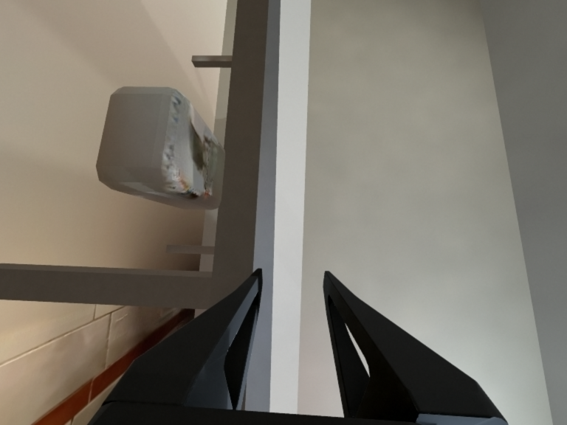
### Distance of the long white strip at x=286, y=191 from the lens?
9.6 centimeters

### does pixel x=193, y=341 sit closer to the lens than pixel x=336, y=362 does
Yep

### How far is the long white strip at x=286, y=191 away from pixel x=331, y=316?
7.6 centimeters

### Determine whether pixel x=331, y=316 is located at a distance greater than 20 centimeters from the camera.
Nope

